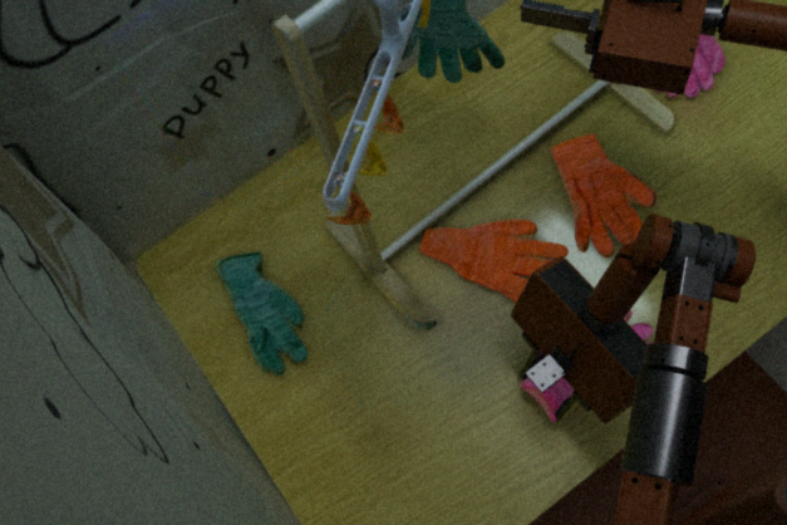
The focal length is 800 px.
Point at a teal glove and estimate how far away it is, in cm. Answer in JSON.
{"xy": [266, 322], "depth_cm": 103.5}
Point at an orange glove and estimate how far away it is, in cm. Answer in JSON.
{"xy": [493, 264], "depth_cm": 102.6}
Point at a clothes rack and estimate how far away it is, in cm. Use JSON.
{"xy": [353, 244], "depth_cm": 106.8}
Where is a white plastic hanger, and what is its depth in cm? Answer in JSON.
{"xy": [392, 34], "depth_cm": 73.8}
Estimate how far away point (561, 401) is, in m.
0.930
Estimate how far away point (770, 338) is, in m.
1.687
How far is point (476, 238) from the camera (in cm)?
104.5
